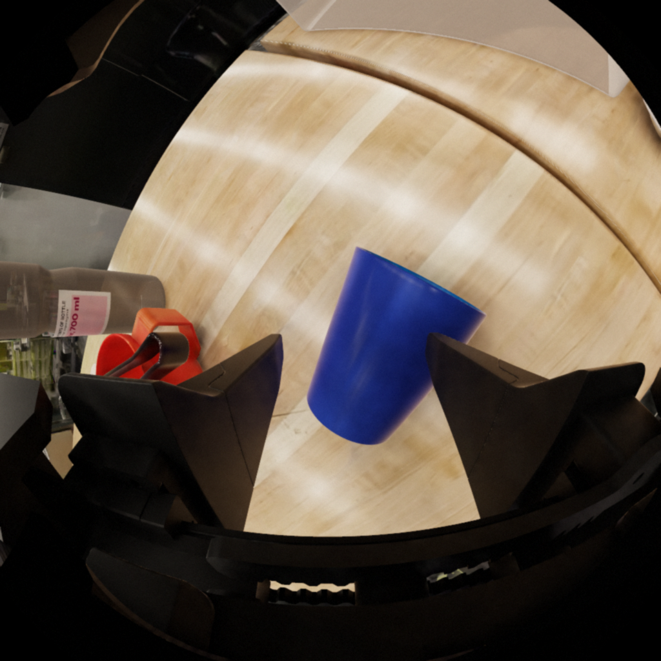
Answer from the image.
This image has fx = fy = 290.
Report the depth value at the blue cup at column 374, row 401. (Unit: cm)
Maybe 14.1 cm.
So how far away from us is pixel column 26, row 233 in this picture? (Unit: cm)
Close to 81.8 cm.
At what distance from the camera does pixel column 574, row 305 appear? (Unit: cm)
It's roughly 14.9 cm from the lens.
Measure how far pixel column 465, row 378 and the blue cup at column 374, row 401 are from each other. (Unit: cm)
That's roughly 6.6 cm.
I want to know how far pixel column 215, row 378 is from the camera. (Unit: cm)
It's about 6.7 cm away.
